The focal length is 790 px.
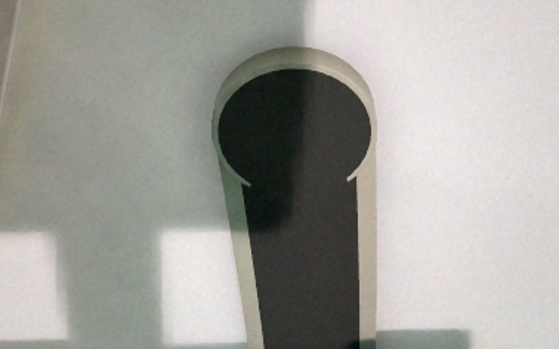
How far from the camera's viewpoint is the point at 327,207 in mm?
100

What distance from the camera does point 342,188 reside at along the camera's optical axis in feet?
0.321

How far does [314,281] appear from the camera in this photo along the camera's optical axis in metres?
0.108

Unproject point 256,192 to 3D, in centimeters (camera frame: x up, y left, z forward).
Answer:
(-0.2, 0.3, 9.8)

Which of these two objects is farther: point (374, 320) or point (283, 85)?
point (374, 320)

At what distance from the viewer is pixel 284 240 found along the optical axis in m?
0.103

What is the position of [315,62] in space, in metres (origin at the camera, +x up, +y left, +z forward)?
(0.012, -0.004, 0.087)

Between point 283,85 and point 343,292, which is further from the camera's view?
point 343,292

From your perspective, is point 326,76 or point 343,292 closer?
point 326,76

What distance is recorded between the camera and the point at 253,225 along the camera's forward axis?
4.02 inches

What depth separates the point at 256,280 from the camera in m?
0.109

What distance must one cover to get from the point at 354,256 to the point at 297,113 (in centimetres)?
2.5

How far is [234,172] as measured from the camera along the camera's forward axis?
0.096 metres

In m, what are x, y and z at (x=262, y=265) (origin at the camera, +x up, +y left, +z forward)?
(-0.012, 0.002, 0.106)

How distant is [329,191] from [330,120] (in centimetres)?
1.1

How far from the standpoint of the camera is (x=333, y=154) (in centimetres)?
9.4

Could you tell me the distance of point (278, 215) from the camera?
100 millimetres
